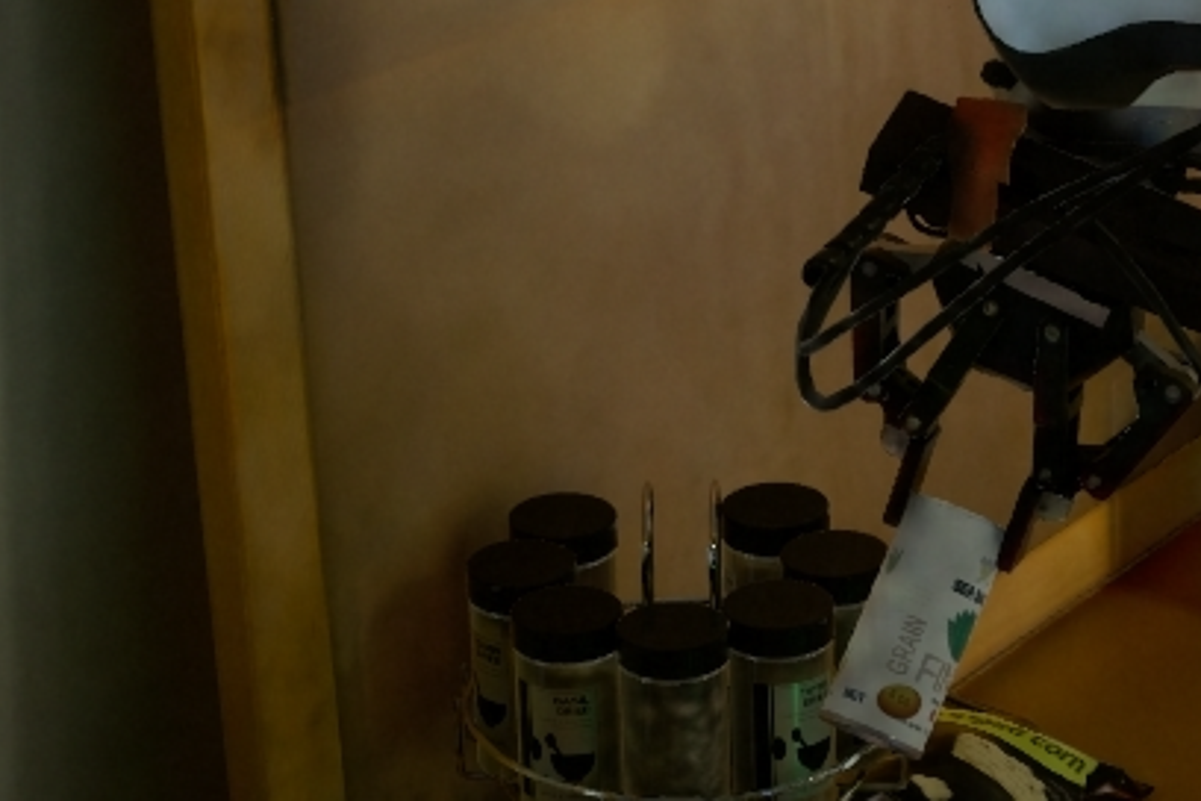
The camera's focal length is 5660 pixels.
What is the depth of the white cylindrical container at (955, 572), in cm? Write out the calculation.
Real size ≈ 9.3 cm
Opposite edges: (867, 741), (963, 509)
Size in the image = √((963 - 867)² + (741 - 509)²) = 251 px
Distance from the camera = focal length · real size / size in the image = 5660 · 9.3 / 251 = 209.7 cm
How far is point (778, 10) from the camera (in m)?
2.440
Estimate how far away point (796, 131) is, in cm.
246.7
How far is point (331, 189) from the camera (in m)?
2.209
